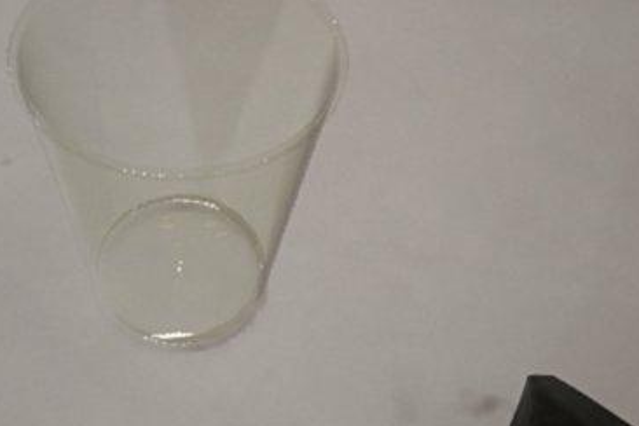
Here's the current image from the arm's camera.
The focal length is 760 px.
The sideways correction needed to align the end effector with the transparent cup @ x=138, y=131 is 2.1 cm left.
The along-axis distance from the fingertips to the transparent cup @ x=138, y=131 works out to 12.2 cm.
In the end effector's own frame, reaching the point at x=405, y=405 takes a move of 5.7 cm right, 5.6 cm down and 8.9 cm forward.
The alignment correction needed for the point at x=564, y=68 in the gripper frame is 14.1 cm right and 2.3 cm up.
